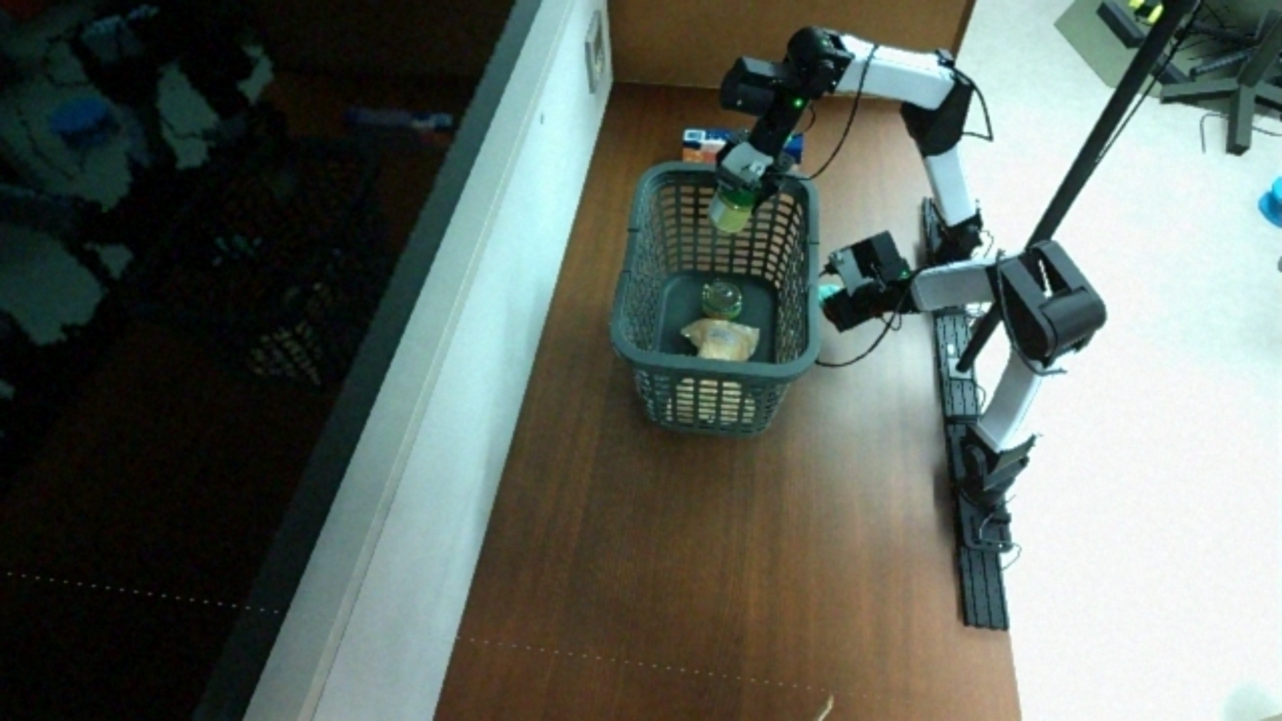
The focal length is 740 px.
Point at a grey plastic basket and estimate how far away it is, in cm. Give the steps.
Pixel: (762, 383)
Opposite edges: (615, 288), (819, 310)
Apparent size = sqrt((819 - 615)**2 + (310 - 288)**2) = 205 px
Actual size ~ 30.4 cm
Depth = focal length * actual size / apparent size = 740 * 30.4 / 205 = 109.7 cm
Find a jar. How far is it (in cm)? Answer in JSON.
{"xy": [724, 217], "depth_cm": 119.6}
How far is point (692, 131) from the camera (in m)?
1.653
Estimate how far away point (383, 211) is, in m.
0.863
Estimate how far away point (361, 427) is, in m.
0.861
